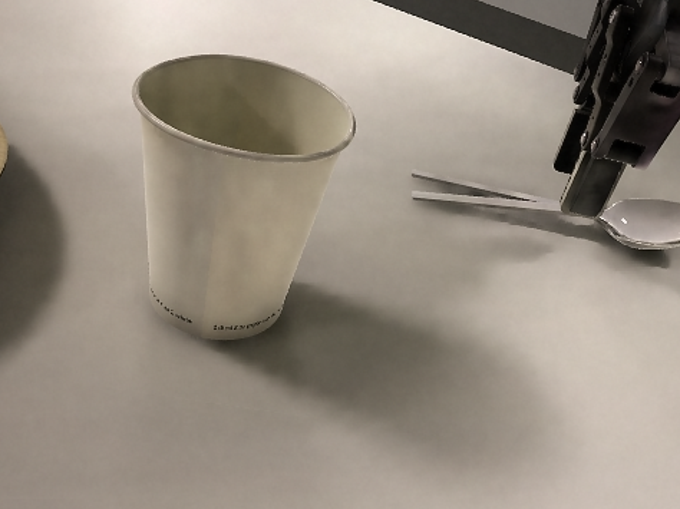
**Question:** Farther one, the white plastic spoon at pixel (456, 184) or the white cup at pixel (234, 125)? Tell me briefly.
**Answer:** The white plastic spoon, by depth.

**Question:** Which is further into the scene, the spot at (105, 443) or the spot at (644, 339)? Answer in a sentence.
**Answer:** I'd go with the spot at (644, 339).

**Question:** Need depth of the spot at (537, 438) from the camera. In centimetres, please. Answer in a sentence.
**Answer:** The spot at (537, 438) sits about 30.3 centimeters away.

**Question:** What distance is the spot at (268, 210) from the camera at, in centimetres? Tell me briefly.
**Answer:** Somewhere near 27.0 centimeters.

